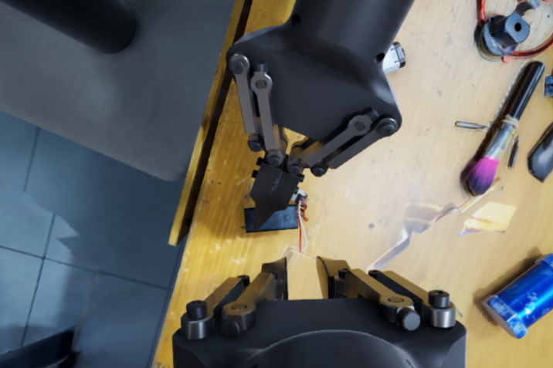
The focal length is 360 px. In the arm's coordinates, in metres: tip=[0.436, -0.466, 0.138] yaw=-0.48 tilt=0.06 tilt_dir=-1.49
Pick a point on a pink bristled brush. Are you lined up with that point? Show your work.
Pink bristled brush: pixel (529, 75)
Spot straight below the gripper: (294, 235)
Offset right in the image ≈ 0.184 m
Offset up in the image ≈ 0.122 m
Image right, in the arm's axes = (cos(yaw), sin(yaw)) = (cos(-0.48), sin(-0.48)) = (0.887, -0.462)
Image up, in the arm's axes = (-sin(yaw), cos(yaw)) = (0.462, 0.887)
Move = offset right × image right + offset up × image up = 0.184 × (0.887, -0.462) + 0.122 × (0.462, 0.887) = (0.220, 0.023) m
Goal = tip + move = (0.436, -0.466) + (0.220, 0.023) = (0.656, -0.443) m
Length of the move = √(0.220² + 0.023²) = 0.221 m
Lined up (within 0.02 m)? 0.221 ≥ 0.02, so no
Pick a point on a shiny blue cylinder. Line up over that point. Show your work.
Shiny blue cylinder: pixel (525, 298)
Spot straight below the gripper: (294, 235)
Offset right in the image ≈ 0.178 m
Offset up in the image ≈ -0.051 m
Image right, in the arm's axes = (cos(yaw), sin(yaw)) = (cos(-0.48), sin(-0.48)) = (0.887, -0.462)
Image up, in the arm's axes = (-sin(yaw), cos(yaw)) = (0.462, 0.887)
Move = offset right × image right + offset up × image up = 0.178 × (0.887, -0.462) + (-0.051) × (0.462, 0.887) = (0.134, -0.127) m
Goal = tip + move = (0.436, -0.466) + (0.134, -0.127) = (0.570, -0.593) m
Length of the move = √(0.134² + (-0.127)²) = 0.185 m
Already lined up (within 0.02 m)? 0.185 ≥ 0.02, so no
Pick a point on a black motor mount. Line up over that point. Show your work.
Black motor mount: pixel (506, 35)
Spot straight below the gripper: (294, 235)
Offset right in the image ≈ 0.156 m
Offset up in the image ≈ 0.149 m
Image right, in the arm's axes = (cos(yaw), sin(yaw)) = (cos(-0.48), sin(-0.48)) = (0.887, -0.462)
Image up, in the arm's axes = (-sin(yaw), cos(yaw)) = (0.462, 0.887)
Move = offset right × image right + offset up × image up = 0.156 × (0.887, -0.462) + 0.149 × (0.462, 0.887) = (0.207, 0.060) m
Goal = tip + move = (0.436, -0.466) + (0.207, 0.060) = (0.643, -0.406) m
Length of the move = √(0.207² + 0.060²) = 0.216 m
Already lined up (within 0.02 m)? 0.216 ≥ 0.02, so no
